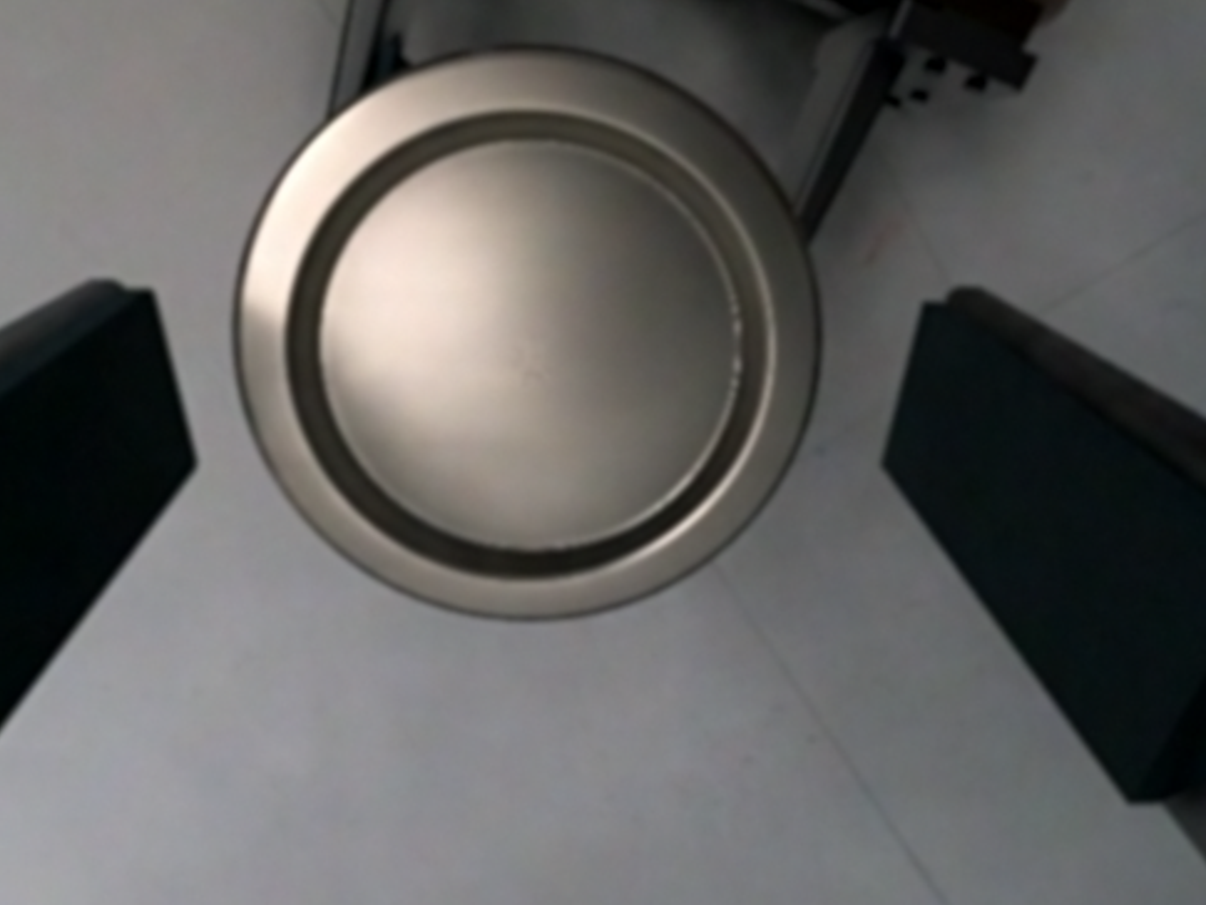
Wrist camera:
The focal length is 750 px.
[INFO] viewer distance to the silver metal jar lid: 10cm
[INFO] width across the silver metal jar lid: 7cm
